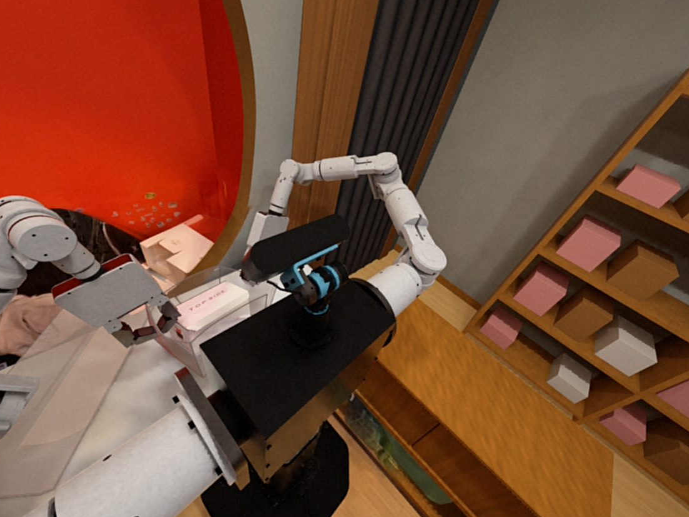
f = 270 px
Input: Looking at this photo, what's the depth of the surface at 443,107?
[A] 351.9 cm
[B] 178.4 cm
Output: B
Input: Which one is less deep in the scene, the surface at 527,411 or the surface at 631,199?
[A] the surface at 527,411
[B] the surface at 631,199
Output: A
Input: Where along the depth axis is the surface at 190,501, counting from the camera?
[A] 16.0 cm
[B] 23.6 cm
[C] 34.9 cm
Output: C
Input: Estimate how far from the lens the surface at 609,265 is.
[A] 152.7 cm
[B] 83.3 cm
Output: A
